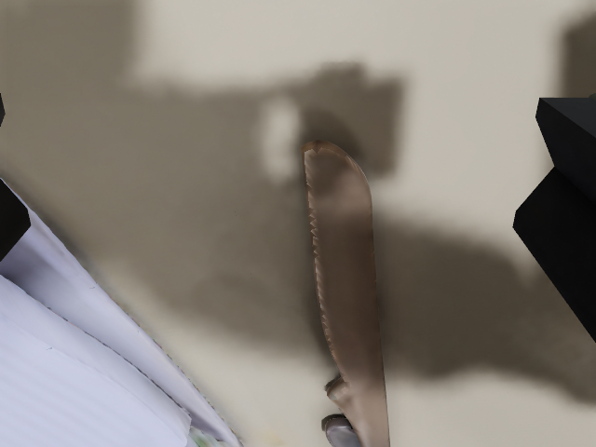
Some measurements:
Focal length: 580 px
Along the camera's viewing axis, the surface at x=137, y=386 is 0.224 meters out.
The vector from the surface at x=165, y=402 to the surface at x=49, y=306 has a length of 0.059 meters.
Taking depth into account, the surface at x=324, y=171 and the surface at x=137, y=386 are 0.113 meters apart.
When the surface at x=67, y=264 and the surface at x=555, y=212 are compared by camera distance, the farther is the surface at x=67, y=264.
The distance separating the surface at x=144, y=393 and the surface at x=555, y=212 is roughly 0.185 meters.
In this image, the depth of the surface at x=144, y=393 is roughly 0.225 meters.
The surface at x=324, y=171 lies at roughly 0.187 meters from the camera.
